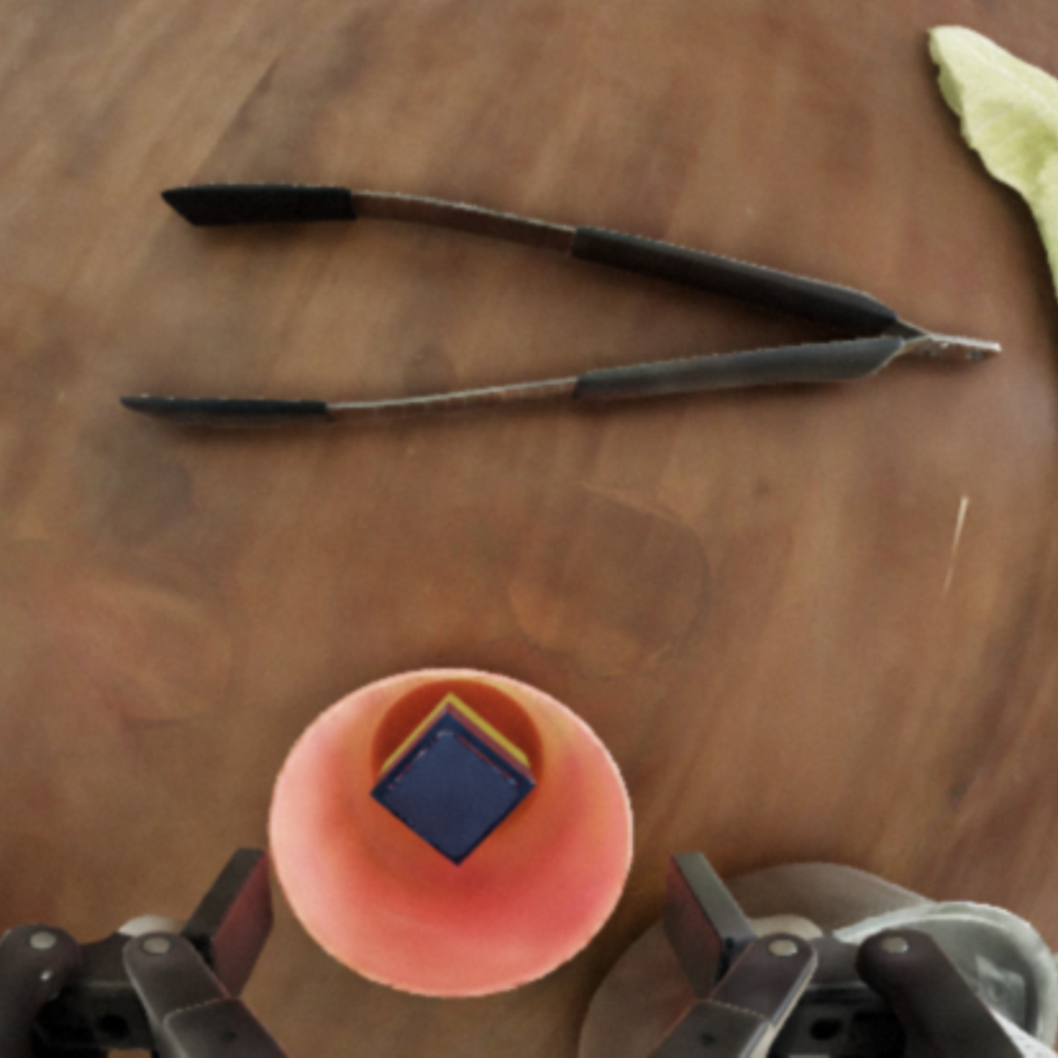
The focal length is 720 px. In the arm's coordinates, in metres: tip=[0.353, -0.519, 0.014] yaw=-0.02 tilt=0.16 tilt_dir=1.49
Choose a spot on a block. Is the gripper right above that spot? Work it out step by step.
Block: pixel (457, 787)
Spot straight below the gripper: (472, 833)
Offset right in the picture: about -0.003 m
Offset up in the picture: about 0.014 m
Picture right, in the arm's axes = (cos(yaw), sin(yaw)) = (cos(-0.02), sin(-0.02)) = (1.000, -0.020)
Picture up, in the arm's axes = (-sin(yaw), cos(yaw)) = (0.020, 1.000)
Move = offset right * picture right + offset up * picture up = -0.003 * (1.000, -0.020) + 0.014 * (0.020, 1.000) = (-0.003, 0.014) m
Target = tip + move = (0.353, -0.519) + (-0.003, 0.014) = (0.350, -0.505) m
Distance to move = sqrt((-0.003)^2 + 0.014^2) = 0.014 m
Lined up (within 0.02 m)? 0.014 < 0.02, so yes
